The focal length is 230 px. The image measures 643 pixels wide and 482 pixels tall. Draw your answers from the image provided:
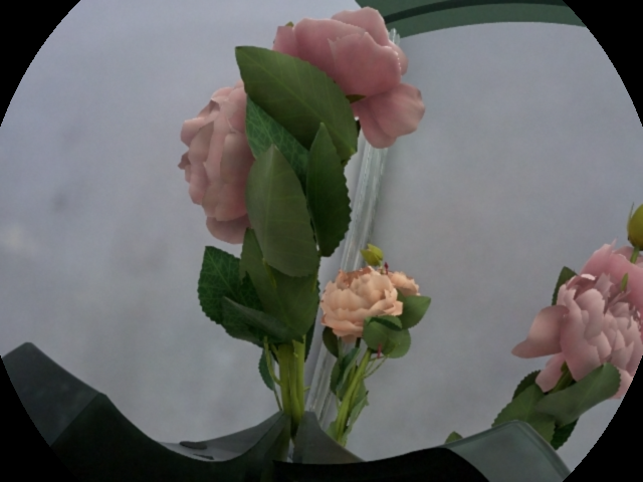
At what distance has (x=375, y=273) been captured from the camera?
202 millimetres

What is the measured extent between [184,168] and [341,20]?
89 mm

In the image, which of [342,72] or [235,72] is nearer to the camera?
[342,72]

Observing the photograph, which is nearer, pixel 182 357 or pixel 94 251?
pixel 94 251

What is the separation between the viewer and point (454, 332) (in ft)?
0.85

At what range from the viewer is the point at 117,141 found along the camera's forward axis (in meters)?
0.13

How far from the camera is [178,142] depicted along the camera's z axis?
0.573ft

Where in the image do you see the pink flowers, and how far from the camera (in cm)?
(247,170), 7.3 cm

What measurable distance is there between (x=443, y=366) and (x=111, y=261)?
1.282ft

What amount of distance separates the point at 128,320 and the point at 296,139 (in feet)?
0.70

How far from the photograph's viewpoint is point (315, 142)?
0.07 meters

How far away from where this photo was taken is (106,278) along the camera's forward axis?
0.14 meters

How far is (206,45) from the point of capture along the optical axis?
165 millimetres

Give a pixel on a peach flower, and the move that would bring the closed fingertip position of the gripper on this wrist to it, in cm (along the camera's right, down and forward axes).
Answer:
(387,303), offset (6.4, -3.0, 8.4)

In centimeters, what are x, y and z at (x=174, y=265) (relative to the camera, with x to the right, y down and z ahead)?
(-13.7, 2.3, 18.9)

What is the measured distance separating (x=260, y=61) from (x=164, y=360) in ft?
0.85

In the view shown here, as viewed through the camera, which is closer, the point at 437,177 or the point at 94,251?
the point at 94,251

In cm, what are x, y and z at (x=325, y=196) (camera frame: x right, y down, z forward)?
(0.1, -1.3, 6.9)

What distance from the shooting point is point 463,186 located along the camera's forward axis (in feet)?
0.94
